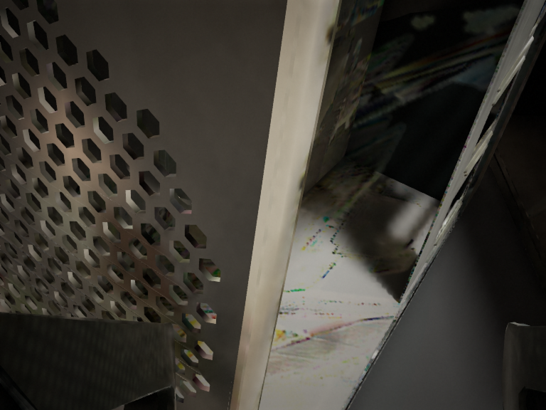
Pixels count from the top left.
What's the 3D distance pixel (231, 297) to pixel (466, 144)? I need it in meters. 0.224 meters
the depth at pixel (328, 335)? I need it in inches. 12.8 inches
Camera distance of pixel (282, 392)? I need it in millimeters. 292 millimeters
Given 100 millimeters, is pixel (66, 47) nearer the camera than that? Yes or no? No
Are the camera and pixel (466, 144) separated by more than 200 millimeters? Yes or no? Yes
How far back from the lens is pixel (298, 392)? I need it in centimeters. 29.4 centimeters
